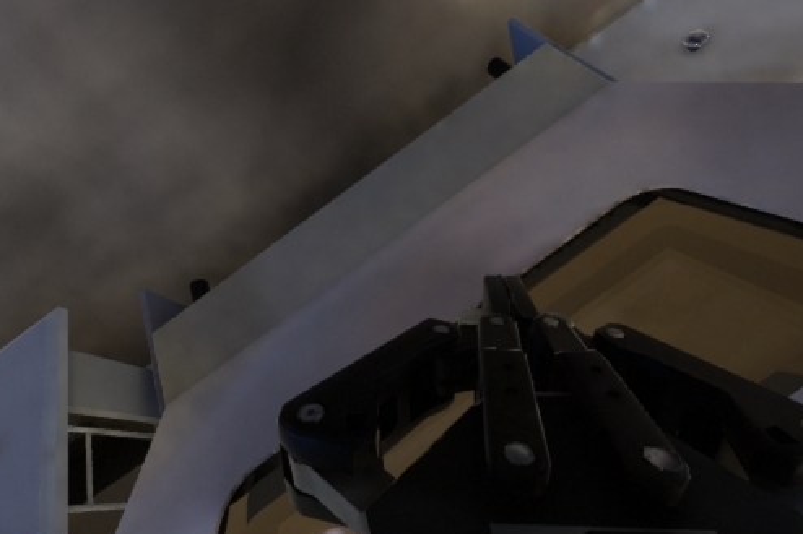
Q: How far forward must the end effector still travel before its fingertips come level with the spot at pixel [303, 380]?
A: Still 164 mm.
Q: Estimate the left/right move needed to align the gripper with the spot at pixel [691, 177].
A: I'd say 170 mm to the right.
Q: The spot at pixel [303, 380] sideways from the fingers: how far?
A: Looks like 157 mm to the left.
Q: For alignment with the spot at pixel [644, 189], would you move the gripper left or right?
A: right
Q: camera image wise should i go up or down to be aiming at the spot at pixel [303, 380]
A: Down, in the camera frame.
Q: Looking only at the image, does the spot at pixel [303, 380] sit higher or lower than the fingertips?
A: The spot at pixel [303, 380] is lower in the image.
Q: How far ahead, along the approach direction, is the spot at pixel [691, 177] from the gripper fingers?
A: About 163 mm along the axis.
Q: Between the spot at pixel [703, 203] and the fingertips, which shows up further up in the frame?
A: In the frame, the spot at pixel [703, 203] appears further up.
